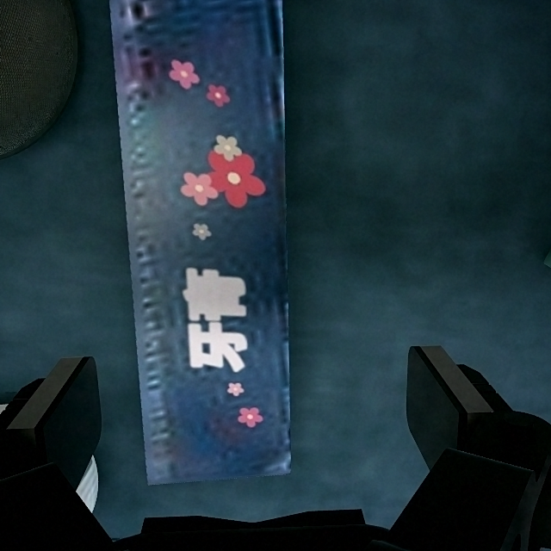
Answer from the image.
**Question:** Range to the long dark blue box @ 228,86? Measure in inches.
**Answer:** 7.1 inches.

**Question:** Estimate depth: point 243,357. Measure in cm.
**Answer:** 20.5 centimeters.

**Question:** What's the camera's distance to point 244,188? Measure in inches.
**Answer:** 7.5 inches.

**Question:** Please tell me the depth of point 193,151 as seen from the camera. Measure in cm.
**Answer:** 18.6 centimeters.

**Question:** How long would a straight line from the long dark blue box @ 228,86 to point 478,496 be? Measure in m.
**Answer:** 0.137 meters.

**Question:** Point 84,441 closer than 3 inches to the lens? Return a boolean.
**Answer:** False

